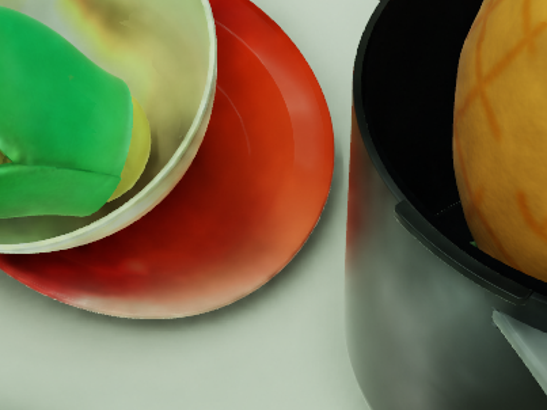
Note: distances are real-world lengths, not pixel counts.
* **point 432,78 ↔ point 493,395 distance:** 3 inches
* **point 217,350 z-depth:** 18 inches
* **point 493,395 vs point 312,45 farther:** Point 312,45
